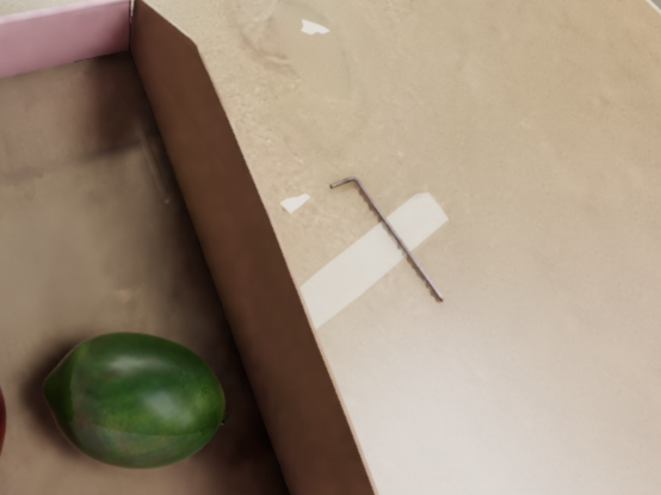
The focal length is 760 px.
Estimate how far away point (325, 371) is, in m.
0.285
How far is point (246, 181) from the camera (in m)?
0.315
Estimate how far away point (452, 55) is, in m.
0.497
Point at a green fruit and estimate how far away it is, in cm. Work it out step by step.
Position in the image: (129, 422)
Opposite edges: (78, 343), (190, 455)
Apparent size = √((190 − 78)² + (455 − 343)²) = 158 px
True size ≈ 7.0 cm
Distance from the camera = focal length × true size ÷ apparent size = 760 × 7.0 ÷ 158 = 33.7 cm
